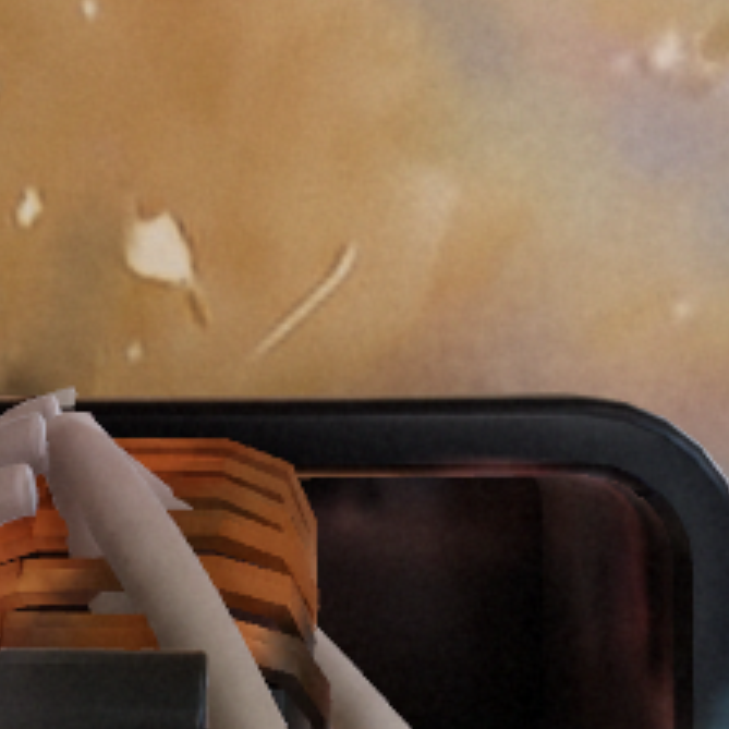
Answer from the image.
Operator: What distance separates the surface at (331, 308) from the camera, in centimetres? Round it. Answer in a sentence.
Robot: In this image, the depth of the surface at (331, 308) is roughly 23 centimetres.
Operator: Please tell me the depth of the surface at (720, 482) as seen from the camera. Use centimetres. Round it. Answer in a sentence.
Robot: The surface at (720, 482) lies at roughly 17 centimetres from the camera.
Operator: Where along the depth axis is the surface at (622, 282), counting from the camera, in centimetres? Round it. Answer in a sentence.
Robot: Seen from the camera, the surface at (622, 282) lies at a depth of 23 centimetres.
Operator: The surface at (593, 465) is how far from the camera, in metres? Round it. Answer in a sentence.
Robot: In this image, the depth of the surface at (593, 465) is roughly 0.17 metres.
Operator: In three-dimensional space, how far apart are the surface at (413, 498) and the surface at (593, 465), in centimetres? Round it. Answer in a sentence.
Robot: The distance from the surface at (413, 498) to the surface at (593, 465) is 6 centimetres.
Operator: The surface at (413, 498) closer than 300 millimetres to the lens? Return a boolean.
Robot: True
